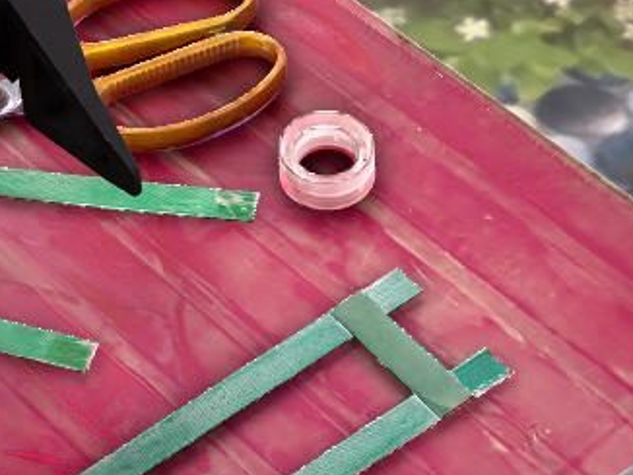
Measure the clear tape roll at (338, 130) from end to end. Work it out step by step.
Real size ~ 4.1 cm
Edge pixels: (279, 159), (374, 159)
Size in pixels = 374 - 279 = 95 px
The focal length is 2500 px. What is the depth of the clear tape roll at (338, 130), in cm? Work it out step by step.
Depth = focal length * real size / size in pixels = 2500 * 4.1 / 95 = 107.9 cm
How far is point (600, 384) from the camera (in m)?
0.949
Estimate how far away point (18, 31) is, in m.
0.871
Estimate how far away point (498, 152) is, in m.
1.027
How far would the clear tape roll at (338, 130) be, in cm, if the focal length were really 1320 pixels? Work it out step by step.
Depth = focal length * real size / size in pixels = 1320 * 4.1 / 95 = 57.0 cm
